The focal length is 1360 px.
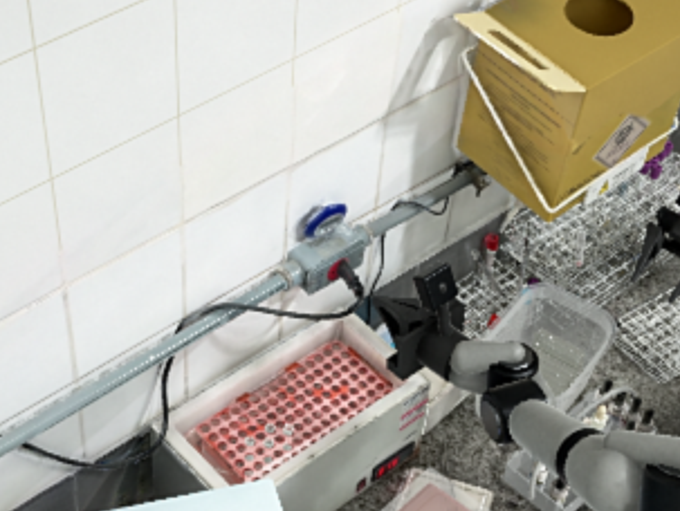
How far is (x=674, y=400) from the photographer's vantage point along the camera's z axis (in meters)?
1.997

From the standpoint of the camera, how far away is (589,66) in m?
1.598

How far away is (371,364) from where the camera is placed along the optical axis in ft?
6.018

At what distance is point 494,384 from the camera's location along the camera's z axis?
1530 millimetres

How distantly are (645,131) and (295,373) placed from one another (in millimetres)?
549

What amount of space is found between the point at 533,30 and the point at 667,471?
0.617m

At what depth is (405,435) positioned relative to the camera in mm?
1824

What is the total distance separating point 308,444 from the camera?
172.5 cm

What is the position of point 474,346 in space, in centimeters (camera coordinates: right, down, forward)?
(15.1, 10.3, 153.2)

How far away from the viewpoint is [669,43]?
5.381ft

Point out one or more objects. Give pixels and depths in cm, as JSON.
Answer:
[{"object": "white water bath", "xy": [304, 476], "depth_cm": 168.4}, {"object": "red tube rack", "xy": [209, 444], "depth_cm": 171.0}]

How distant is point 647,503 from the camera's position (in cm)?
123.7

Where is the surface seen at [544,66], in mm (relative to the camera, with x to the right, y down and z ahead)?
(233, -215, 1583)
